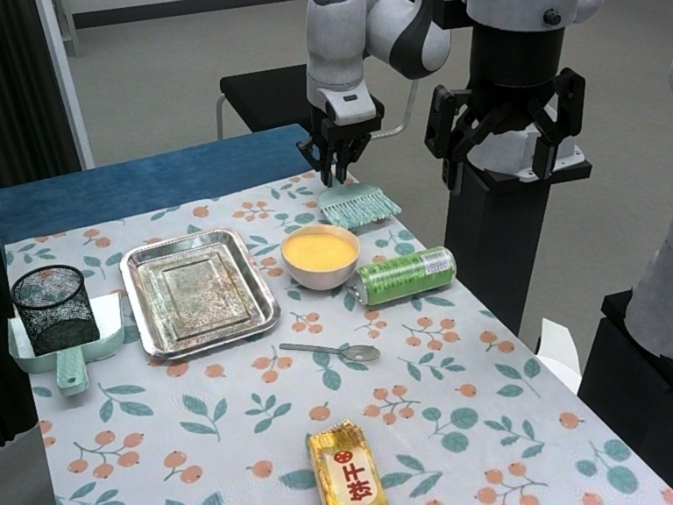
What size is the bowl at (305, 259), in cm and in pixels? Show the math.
Physical span: about 11.1 cm
Edge pixels: (282, 257), (359, 257)
Span in the image = 359 - 282 = 77 px
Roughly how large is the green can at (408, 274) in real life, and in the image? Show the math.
Physical span: about 15.3 cm
Edge pixels: (354, 289), (455, 262)
Span in the image = sqrt((455 - 354)^2 + (289 - 262)^2) = 105 px
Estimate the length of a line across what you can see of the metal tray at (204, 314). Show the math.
Physical span: about 18.7 cm
Edge pixels: (132, 310), (260, 270)
Span in the image = sqrt((260 - 132)^2 + (310 - 270)^2) = 134 px
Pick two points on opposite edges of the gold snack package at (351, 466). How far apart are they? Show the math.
Physical span: about 6.7 cm
Edge pixels: (315, 478), (373, 460)
Span in the image = sqrt((373 - 315)^2 + (478 - 460)^2) = 61 px
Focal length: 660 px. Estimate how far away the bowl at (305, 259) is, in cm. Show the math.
Depth = focal length * physical span / span in the image = 660 * 11.1 / 77 = 95.1 cm
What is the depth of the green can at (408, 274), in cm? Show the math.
Depth = focal length * physical span / span in the image = 660 * 15.3 / 105 = 96.2 cm
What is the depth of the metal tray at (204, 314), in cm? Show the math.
Depth = focal length * physical span / span in the image = 660 * 18.7 / 134 = 92.1 cm
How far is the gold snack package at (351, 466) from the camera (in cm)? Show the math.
Depth = focal length * physical span / span in the image = 660 * 6.7 / 61 = 72.5 cm
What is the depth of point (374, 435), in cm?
77.5
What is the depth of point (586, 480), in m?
0.731
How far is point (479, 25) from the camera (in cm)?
53.5
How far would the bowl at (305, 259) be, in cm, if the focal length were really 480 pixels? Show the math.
Depth = focal length * physical span / span in the image = 480 * 11.1 / 77 = 69.2 cm
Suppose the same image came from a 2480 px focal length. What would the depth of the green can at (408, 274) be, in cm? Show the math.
Depth = focal length * physical span / span in the image = 2480 * 15.3 / 105 = 361.4 cm
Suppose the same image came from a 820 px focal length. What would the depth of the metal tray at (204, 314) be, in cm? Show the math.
Depth = focal length * physical span / span in the image = 820 * 18.7 / 134 = 114.4 cm
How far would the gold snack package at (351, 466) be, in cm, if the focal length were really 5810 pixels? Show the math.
Depth = focal length * physical span / span in the image = 5810 * 6.7 / 61 = 638.1 cm
